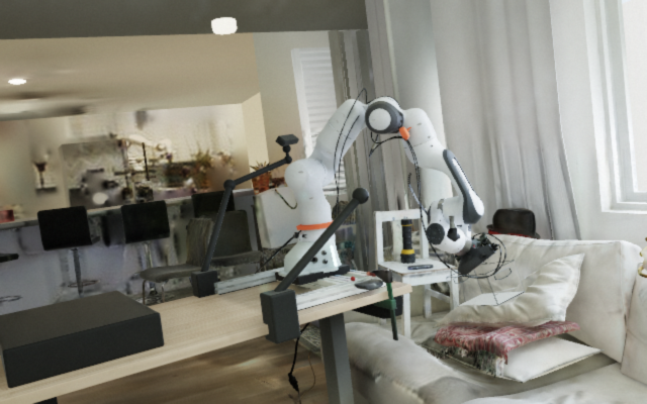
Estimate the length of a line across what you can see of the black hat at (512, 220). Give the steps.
Real span ~ 19.1 cm
Edge pixels: (492, 218), (535, 224)
Span in the image = sqrt((535 - 492)**2 + (224 - 218)**2) = 43 px
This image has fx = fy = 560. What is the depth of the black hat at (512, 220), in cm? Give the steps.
Distance = focal length * real span / span in the image = 560 * 19.1 / 43 = 248.7 cm
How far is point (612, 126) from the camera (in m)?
2.241
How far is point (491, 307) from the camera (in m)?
2.045
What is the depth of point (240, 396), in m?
2.911
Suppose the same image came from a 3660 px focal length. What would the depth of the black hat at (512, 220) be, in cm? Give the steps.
Distance = focal length * real span / span in the image = 3660 * 19.1 / 43 = 1625.7 cm
